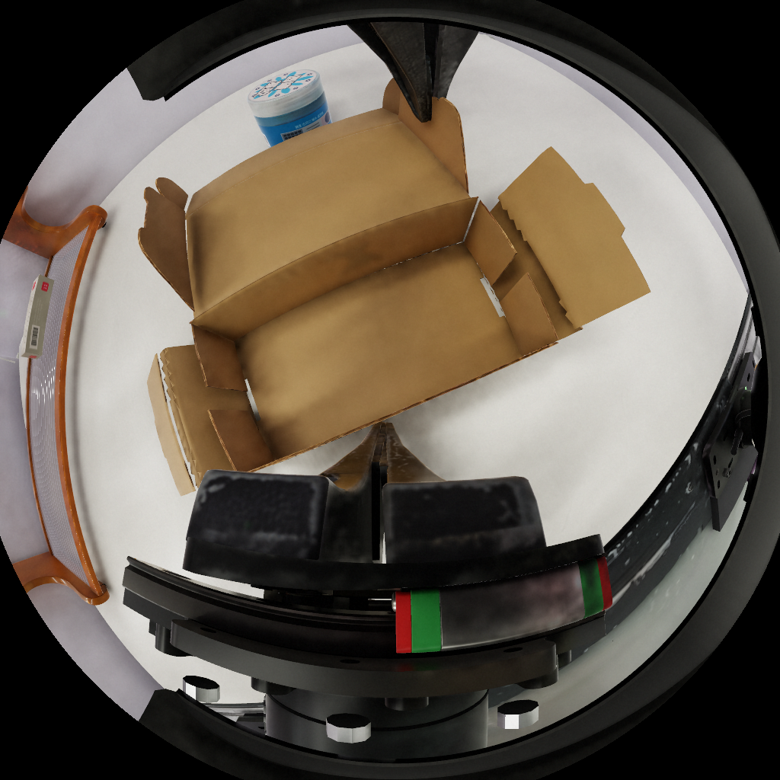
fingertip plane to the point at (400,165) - 4.2 inches
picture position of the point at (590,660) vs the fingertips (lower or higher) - Lower
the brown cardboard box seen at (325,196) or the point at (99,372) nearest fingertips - The brown cardboard box seen at (325,196)
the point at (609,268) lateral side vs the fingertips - Right
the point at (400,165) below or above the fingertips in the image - Above
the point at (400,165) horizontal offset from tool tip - Right: 0.4 inches
